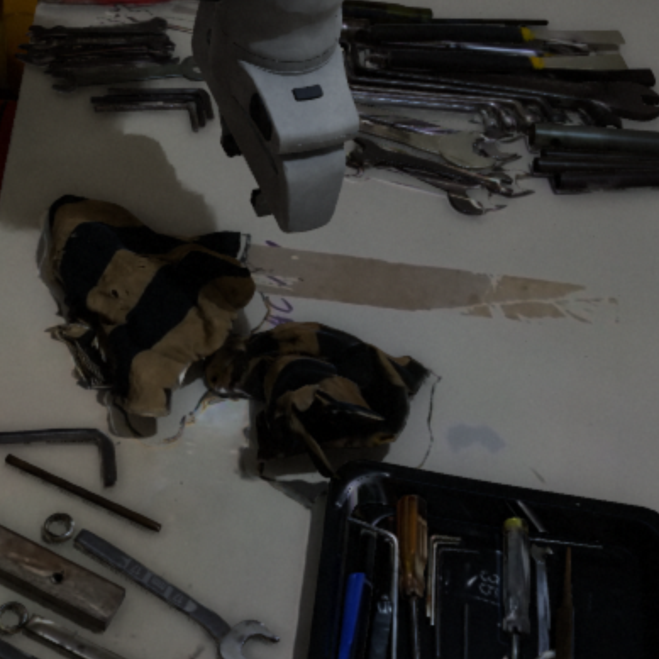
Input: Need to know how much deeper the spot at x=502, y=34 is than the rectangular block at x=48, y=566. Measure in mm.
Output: 410 millimeters
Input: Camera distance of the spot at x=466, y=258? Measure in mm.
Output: 1173 millimeters
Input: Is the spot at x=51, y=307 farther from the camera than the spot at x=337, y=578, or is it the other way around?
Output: The spot at x=51, y=307
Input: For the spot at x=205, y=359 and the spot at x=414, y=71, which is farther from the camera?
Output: The spot at x=414, y=71
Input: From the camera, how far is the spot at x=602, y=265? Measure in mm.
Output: 1194 millimeters
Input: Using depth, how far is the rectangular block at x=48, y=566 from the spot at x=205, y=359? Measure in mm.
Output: 215 millimeters
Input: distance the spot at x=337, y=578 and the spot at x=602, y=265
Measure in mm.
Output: 436 millimeters
